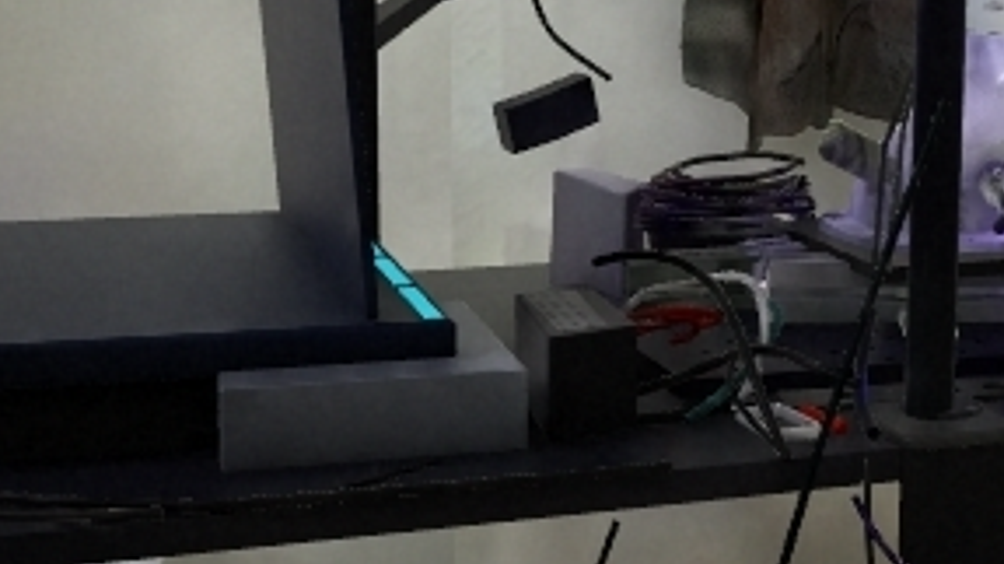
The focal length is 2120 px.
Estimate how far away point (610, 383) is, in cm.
117.2
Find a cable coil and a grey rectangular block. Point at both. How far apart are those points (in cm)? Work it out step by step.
Cable coil: pixel (676, 197), depth ≈ 145.0 cm
Grey rectangular block: pixel (257, 432), depth ≈ 109.2 cm
Offset across the image ≈ 23.9 cm
Depth offset = 145.0 − 109.2 = 35.8 cm
Straight-line distance = √(offset across the image² + depth offset²) = √(23.9² + 35.8²) = 43.0 cm
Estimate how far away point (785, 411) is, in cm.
119.9
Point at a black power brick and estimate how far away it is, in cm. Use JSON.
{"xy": [571, 345], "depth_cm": 115.3}
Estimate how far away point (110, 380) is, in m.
1.099
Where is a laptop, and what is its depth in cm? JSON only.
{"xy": [271, 289], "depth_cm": 123.1}
